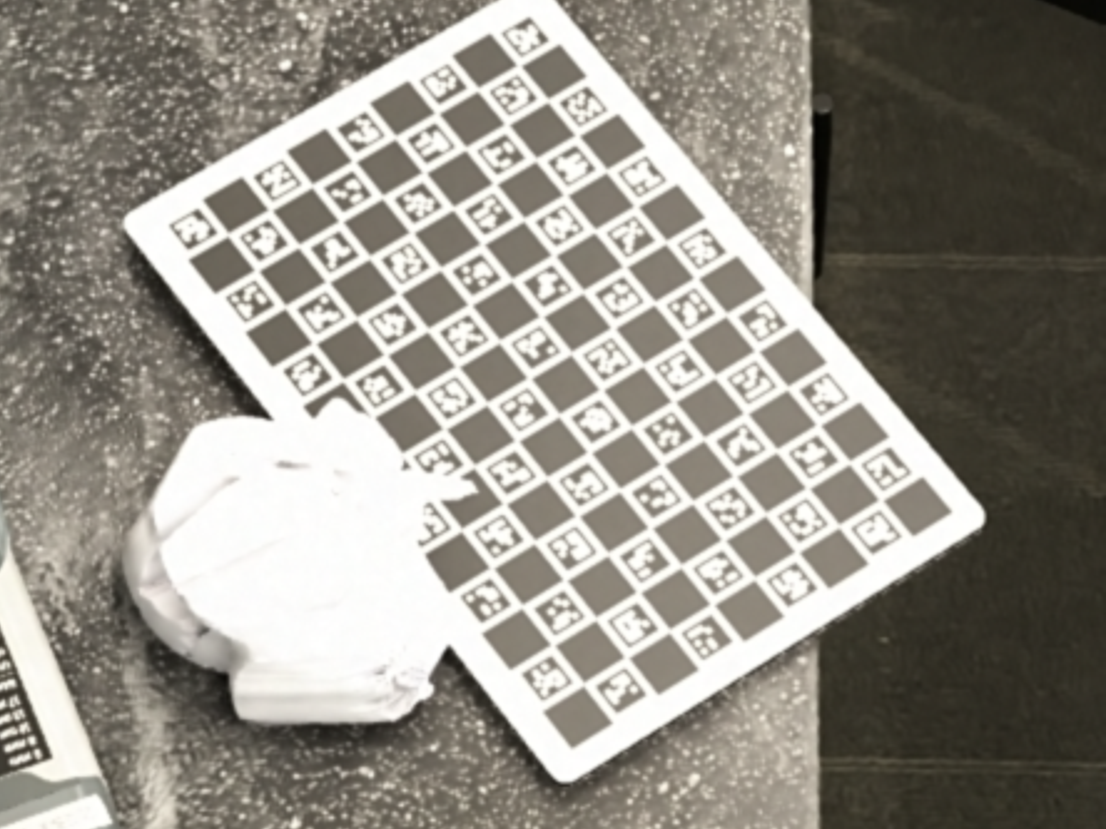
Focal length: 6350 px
<question>Can I get the width of the crumpled white paper at pixel (330, 593)? Give it in m.</question>
<answer>0.12 metres</answer>
<question>I'd like the distance from the camera to the crumpled white paper at pixel (330, 593). Give it in m.</question>
<answer>2.33 metres</answer>
